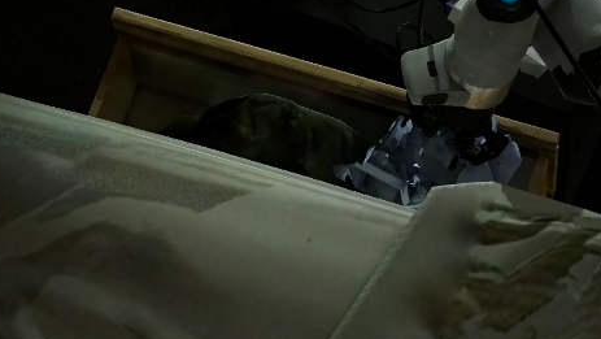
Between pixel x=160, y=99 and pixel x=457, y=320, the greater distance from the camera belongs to pixel x=160, y=99.
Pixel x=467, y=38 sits 3.07 metres from the camera.
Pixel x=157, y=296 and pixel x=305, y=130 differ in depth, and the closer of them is pixel x=157, y=296.
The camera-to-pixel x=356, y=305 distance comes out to 2.92 metres.
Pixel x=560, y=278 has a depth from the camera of 2.90 metres.
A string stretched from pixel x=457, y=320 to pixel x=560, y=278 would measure 0.12 metres.
